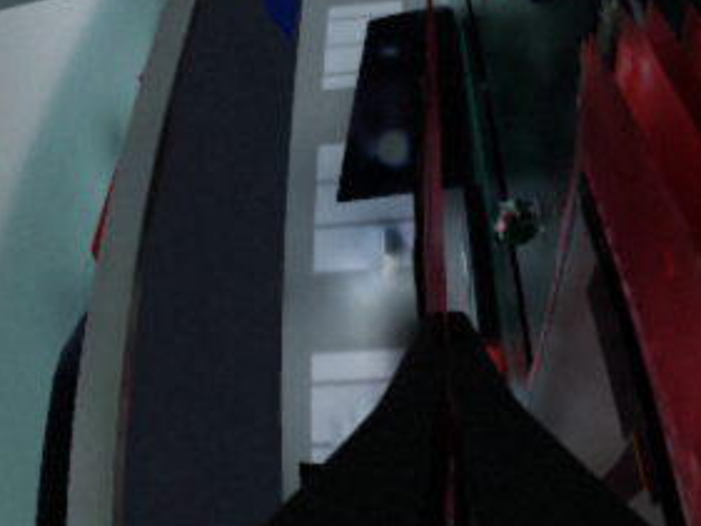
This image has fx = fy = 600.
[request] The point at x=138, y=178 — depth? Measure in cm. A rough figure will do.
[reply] 62
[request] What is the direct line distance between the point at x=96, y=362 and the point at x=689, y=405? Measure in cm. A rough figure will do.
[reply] 52
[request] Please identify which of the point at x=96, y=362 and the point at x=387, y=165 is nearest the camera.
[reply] point at x=96, y=362
